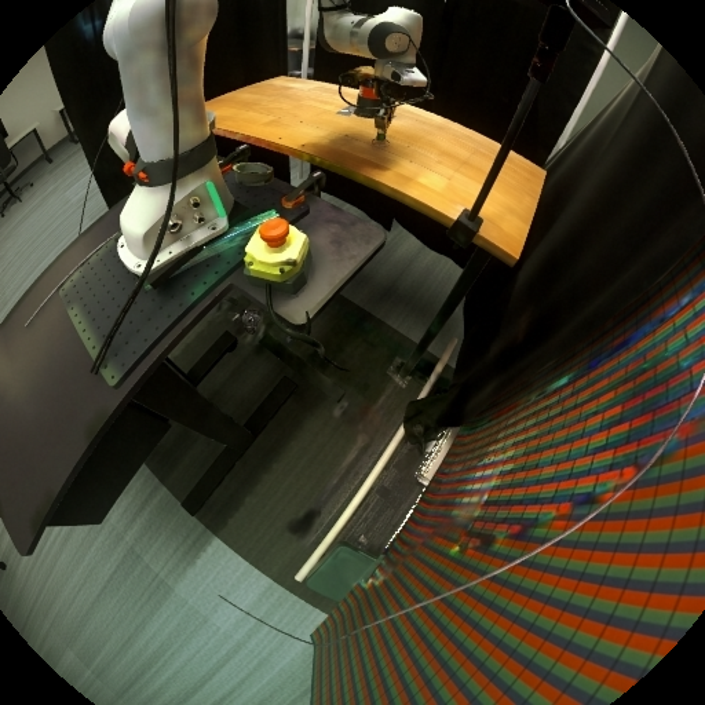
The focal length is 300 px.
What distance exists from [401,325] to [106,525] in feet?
5.597

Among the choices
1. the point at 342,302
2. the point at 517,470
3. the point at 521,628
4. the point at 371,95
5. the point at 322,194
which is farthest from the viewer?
the point at 322,194

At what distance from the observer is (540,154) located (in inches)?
34.06

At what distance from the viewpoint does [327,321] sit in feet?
4.571

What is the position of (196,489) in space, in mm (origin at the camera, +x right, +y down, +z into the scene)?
(-580, 509, 932)

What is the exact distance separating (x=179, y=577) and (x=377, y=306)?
5.067 feet

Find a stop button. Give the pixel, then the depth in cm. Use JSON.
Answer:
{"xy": [271, 254], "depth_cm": 38.3}

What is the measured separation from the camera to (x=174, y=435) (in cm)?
109.4

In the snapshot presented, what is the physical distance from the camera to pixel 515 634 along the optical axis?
21.0 centimetres

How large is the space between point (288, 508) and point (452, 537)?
690 millimetres

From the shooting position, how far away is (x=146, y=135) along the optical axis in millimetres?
247

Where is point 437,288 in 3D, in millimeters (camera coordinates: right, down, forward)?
(455, -344, 1546)

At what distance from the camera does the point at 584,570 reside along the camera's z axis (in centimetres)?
20.2

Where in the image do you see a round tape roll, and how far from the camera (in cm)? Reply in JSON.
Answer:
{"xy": [238, 168], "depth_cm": 52.7}

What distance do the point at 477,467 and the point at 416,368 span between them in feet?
2.149

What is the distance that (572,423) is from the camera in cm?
43.5

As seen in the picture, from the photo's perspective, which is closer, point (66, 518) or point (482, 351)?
point (66, 518)

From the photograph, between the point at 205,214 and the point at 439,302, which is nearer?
the point at 205,214

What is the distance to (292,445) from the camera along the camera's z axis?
114.3 cm
